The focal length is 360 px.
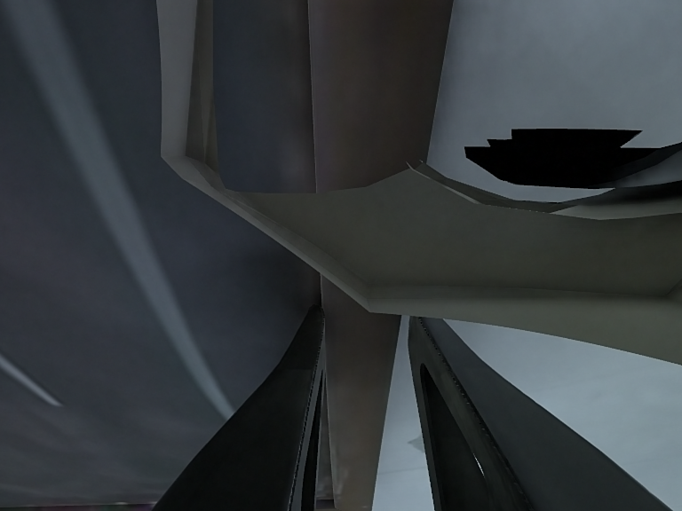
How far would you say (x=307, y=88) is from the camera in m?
0.072

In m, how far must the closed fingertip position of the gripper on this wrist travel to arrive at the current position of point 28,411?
0.151

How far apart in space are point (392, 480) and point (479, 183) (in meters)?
0.229

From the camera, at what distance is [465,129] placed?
3.59 inches

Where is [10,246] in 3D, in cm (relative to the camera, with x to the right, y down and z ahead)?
(-8.8, -0.2, 9.5)

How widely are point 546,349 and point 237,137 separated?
14.8 cm

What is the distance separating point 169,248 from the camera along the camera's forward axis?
0.097 metres

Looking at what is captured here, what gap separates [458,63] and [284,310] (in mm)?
82

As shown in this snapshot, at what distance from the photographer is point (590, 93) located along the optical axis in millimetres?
86

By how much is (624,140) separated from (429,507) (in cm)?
34.6

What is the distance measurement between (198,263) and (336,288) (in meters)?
0.039

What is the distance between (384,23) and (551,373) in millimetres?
166

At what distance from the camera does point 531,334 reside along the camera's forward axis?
14.5cm

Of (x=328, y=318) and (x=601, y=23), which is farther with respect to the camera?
(x=328, y=318)

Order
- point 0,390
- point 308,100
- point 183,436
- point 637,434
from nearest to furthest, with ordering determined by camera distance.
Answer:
point 308,100 → point 0,390 → point 183,436 → point 637,434

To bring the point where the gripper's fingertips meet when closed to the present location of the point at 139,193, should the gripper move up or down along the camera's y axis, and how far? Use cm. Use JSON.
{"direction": "up", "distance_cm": 3.4}

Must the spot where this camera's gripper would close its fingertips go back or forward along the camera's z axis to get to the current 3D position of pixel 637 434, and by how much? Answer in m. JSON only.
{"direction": "forward", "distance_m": 0.094}

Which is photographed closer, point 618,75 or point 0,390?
point 618,75

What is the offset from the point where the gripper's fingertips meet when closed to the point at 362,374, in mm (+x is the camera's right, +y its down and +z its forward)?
(0, 24, 16)

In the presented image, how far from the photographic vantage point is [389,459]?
22.5 centimetres

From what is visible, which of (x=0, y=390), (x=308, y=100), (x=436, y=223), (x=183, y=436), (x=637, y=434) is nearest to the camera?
(x=436, y=223)

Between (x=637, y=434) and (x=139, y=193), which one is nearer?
(x=139, y=193)

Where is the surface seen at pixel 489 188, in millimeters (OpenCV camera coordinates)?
(42, -19, 102)

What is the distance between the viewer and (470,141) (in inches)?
3.66

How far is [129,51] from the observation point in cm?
6.7

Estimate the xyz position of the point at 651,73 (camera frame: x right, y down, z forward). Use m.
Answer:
(0.072, -0.042, 0.083)

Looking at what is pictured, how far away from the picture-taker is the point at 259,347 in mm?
126
